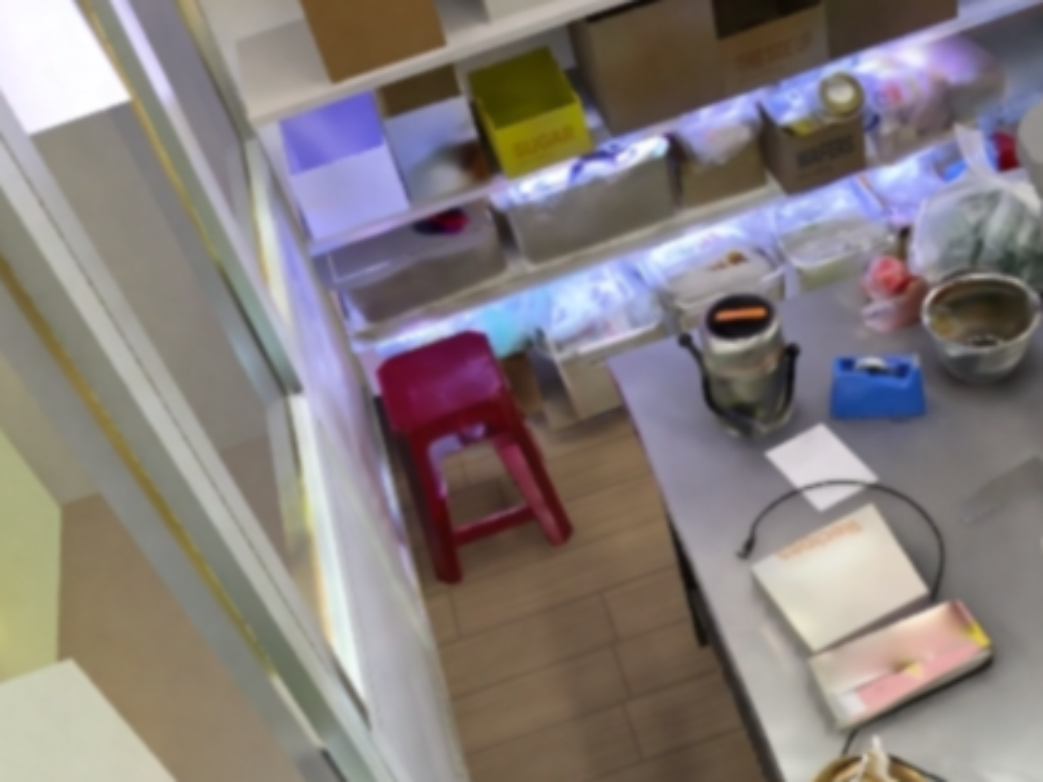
Between the white rectangular box at pixel (831, 602) and the red stool at pixel (422, 387), which is nearer the lens?
The white rectangular box.

dist the white paper at pixel (793, 462) to the red stool at pixel (422, 387)? I need it in m. Round it.
About 1.1 m.

Along the viewing direction, how far away is the metal container at pixel (981, 337)? I need it in m. Round it.
About 2.1 m.

What's the depth to the white paper at pixel (793, 462)? I need it in m. Round it.
About 2.0 m.

Would a ruler show the metal container at pixel (981, 337) as wider than 0.3 m?
No.

How much distance lies between the metal canister at pixel (735, 382) and the metal container at pixel (981, 337), point to point? I need it in m. Round it.
About 0.4 m.

